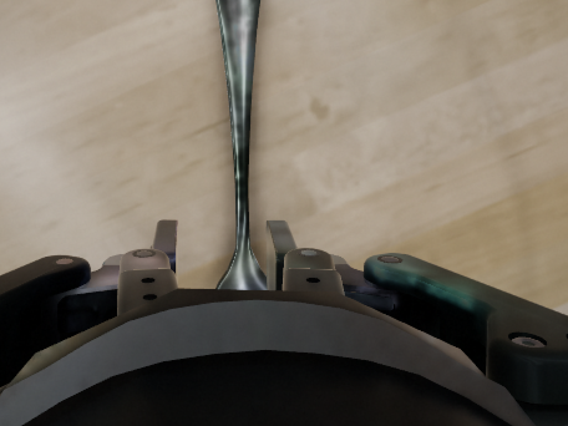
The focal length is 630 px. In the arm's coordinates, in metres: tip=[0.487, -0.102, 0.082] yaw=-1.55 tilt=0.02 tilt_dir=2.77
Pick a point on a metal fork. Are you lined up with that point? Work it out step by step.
Metal fork: pixel (233, 1)
Spot straight below the gripper: (220, 202)
Gap right in the picture ~ 0.005 m
Gap up in the picture ~ 0.082 m
Picture right, in the arm's axes = (cos(yaw), sin(yaw)) = (cos(-1.55), sin(-1.55)) = (0.021, -1.000)
Picture up, in the arm's axes = (-sin(yaw), cos(yaw)) = (1.000, 0.021)
Move = gap right * picture right + gap up * picture up = 0.005 * (0.021, -1.000) + 0.082 * (1.000, 0.021) = (0.082, -0.003) m
New position = tip + move = (0.487, -0.102) + (0.082, -0.003) = (0.569, -0.105) m
Distance to move = sqrt(0.082**2 + (-0.003)**2) = 0.082 m
Lined up (within 0.02 m)? 0.082 >= 0.02, so no
